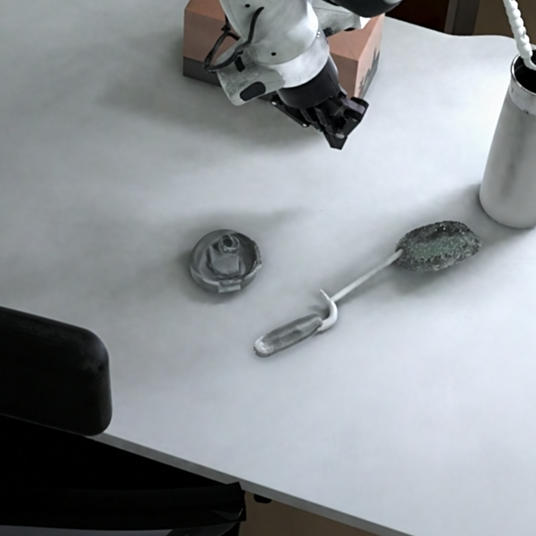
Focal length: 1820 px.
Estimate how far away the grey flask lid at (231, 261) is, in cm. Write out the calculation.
True span ≈ 8.5 cm
Edges: (190, 261), (261, 261)
Apparent span = 261 − 190 = 71 px
Distance = focal length × true span ÷ apparent span = 1820 × 8.5 ÷ 71 = 217.9 cm
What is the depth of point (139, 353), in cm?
209.3
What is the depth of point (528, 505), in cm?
200.9
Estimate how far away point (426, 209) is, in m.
2.288
